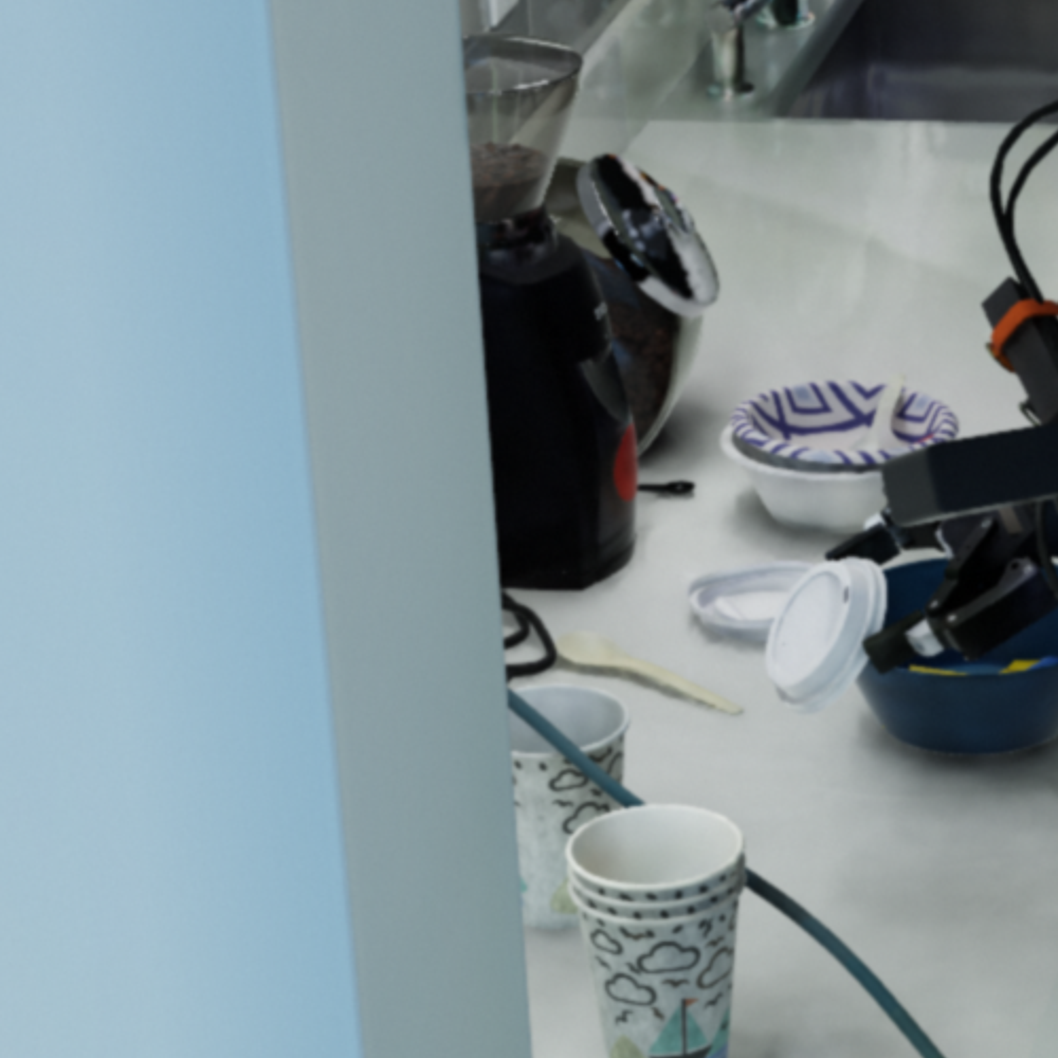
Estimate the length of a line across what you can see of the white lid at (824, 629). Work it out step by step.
Physical size ≈ 9.0 cm
Edges: (790, 708), (856, 559)
Size in pixels = √((856 - 790)² + (708 - 559)²) = 163 px
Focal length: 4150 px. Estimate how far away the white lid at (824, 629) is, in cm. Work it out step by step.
Distance = focal length × physical size / size in pixels = 4150 × 9.0 / 163 = 229.1 cm
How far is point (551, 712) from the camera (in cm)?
228.6
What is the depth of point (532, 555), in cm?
267.5
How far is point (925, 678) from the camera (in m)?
2.385
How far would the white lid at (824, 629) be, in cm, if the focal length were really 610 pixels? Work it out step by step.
Distance = focal length × physical size / size in pixels = 610 × 9.0 / 163 = 33.7 cm
